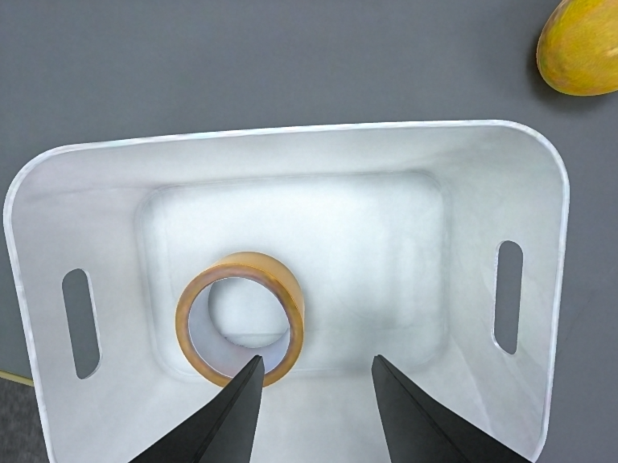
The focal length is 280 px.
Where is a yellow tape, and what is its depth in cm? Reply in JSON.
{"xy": [218, 354], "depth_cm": 21.9}
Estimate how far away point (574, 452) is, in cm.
26.5
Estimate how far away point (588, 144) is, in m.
0.225
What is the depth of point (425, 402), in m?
0.072
